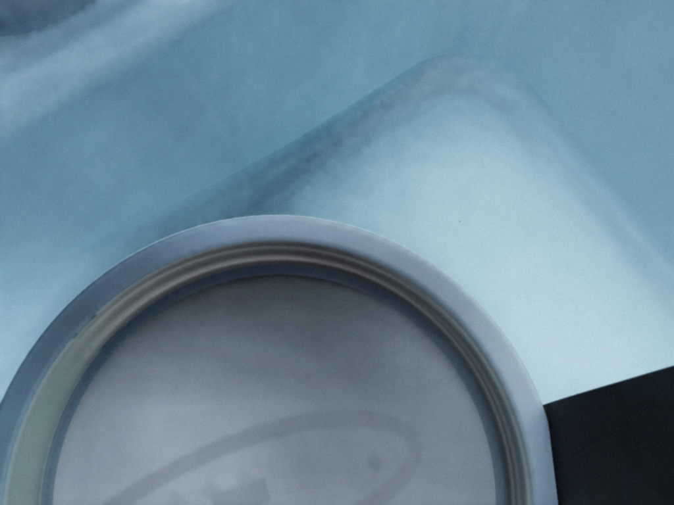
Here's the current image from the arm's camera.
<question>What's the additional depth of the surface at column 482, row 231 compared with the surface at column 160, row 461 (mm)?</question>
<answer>63</answer>
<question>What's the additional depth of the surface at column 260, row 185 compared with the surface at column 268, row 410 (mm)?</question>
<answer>61</answer>
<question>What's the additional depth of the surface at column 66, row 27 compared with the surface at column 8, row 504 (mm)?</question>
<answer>20</answer>
